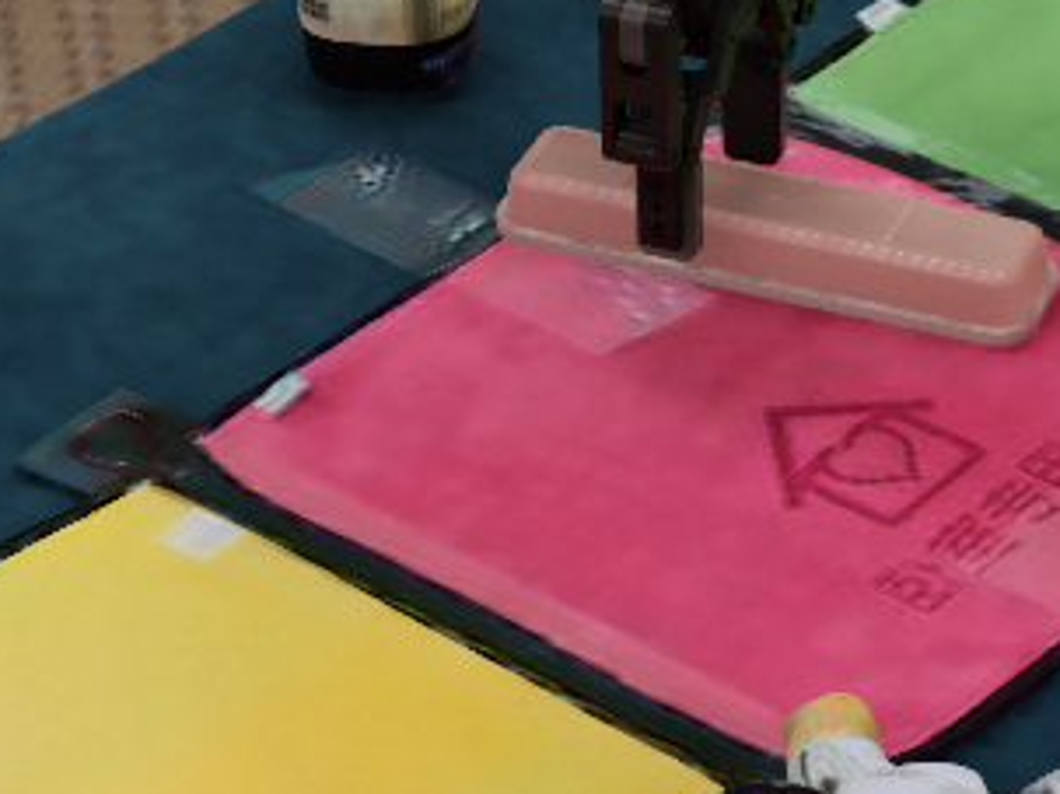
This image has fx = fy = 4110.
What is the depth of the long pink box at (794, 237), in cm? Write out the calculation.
Physical span: about 19.8 cm
Edge pixels: (511, 177), (1055, 293)
Span in the image = sqrt((1055 - 511)^2 + (293 - 177)^2) = 556 px
Distance from the camera = focal length * physical span / span in the image = 4110 * 19.8 / 556 = 146.4 cm
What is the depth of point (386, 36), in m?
1.529
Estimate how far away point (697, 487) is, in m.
1.356
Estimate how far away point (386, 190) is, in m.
1.502
